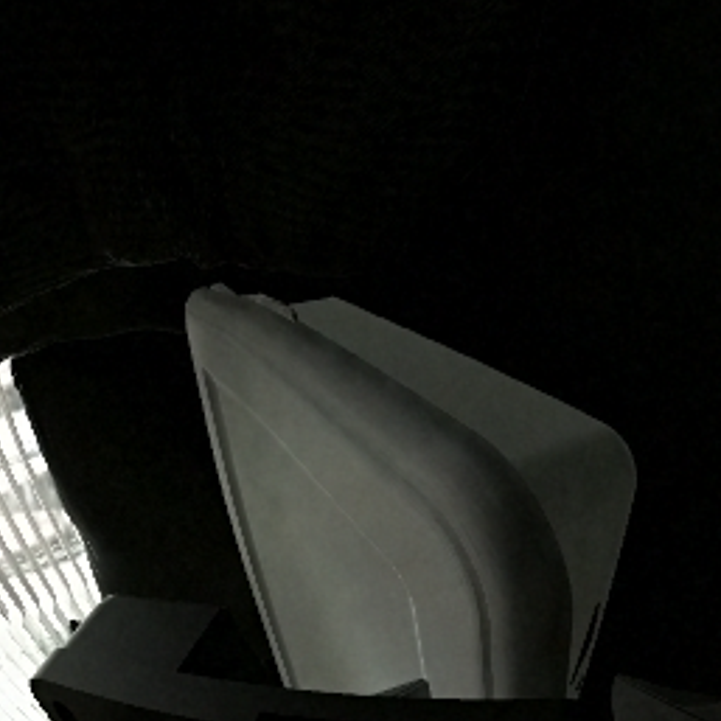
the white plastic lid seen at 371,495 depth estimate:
177 millimetres
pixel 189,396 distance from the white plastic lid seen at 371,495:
464 millimetres
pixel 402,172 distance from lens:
259 millimetres
